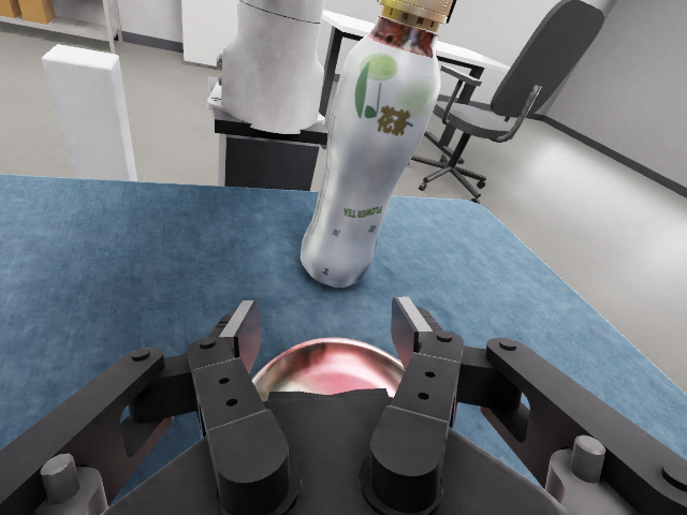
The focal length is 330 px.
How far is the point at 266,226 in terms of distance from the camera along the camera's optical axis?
33.1 centimetres

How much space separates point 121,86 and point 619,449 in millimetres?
705

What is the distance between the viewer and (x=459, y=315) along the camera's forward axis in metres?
0.304

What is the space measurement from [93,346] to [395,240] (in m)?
0.281

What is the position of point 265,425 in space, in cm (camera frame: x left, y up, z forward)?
(1.5, -3.2, 6.3)

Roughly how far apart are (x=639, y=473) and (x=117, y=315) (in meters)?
0.256

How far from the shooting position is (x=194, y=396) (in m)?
0.103

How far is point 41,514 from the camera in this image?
6.1 centimetres

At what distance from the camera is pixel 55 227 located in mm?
260

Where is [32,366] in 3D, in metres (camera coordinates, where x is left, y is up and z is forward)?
(0.173, -0.061, 0.181)

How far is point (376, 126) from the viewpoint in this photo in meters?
0.196

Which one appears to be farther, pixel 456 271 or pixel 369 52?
pixel 456 271

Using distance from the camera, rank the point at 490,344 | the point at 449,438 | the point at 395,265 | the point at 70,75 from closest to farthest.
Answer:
1. the point at 449,438
2. the point at 490,344
3. the point at 395,265
4. the point at 70,75

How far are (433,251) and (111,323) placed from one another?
30.2cm

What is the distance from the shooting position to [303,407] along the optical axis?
8.0cm

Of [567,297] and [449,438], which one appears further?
[567,297]

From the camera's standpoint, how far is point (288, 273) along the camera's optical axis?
289 millimetres
